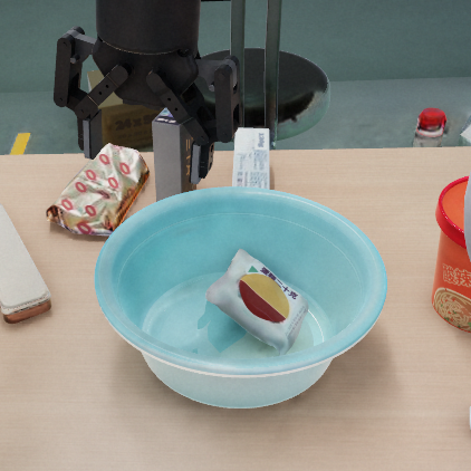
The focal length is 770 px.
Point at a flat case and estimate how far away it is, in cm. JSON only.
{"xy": [15, 305], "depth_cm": 73.0}
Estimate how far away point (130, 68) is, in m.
0.571
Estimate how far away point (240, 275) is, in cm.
72.0
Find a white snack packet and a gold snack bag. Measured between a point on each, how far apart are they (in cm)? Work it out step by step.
White snack packet: at (263, 313), depth ≈ 69.3 cm
Gold snack bag: at (117, 171), depth ≈ 89.5 cm
Offset in the image plane ≈ 21.0 cm
Depth offset = 89.5 − 69.3 = 20.2 cm
Distance = √(offset in the image plane² + depth offset²) = √(21.0² + 20.2²) = 29.1 cm
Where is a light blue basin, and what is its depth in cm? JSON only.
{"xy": [198, 248], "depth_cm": 75.3}
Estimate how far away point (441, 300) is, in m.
0.712
